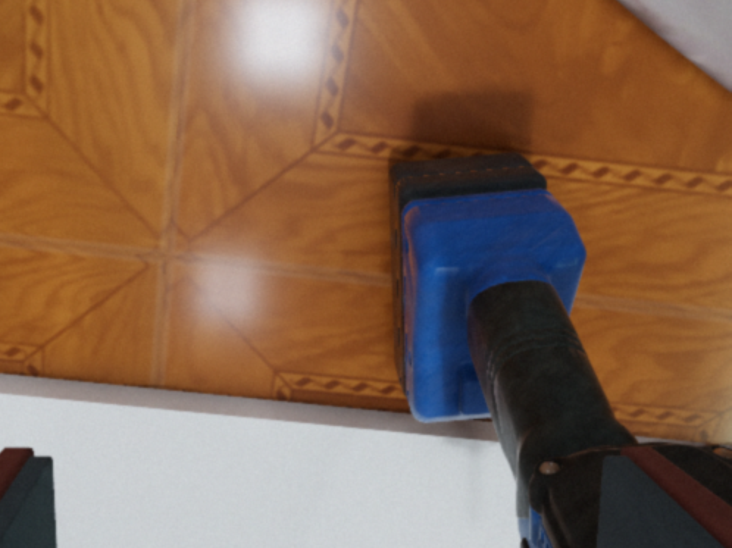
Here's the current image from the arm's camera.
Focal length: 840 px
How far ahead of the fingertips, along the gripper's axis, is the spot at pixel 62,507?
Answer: Roughly 343 mm ahead of the tips.
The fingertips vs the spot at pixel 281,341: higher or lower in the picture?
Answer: In the picture, the fingertips appear lower than the spot at pixel 281,341.
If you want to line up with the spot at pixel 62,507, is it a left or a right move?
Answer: Going by the photo, left.
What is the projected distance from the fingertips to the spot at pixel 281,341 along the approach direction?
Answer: Approx. 337 mm.
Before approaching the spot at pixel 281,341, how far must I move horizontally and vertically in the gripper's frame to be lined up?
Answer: Move the gripper 2 mm right and 71 mm down.
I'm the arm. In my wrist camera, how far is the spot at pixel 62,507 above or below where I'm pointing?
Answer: It's 176 mm down.
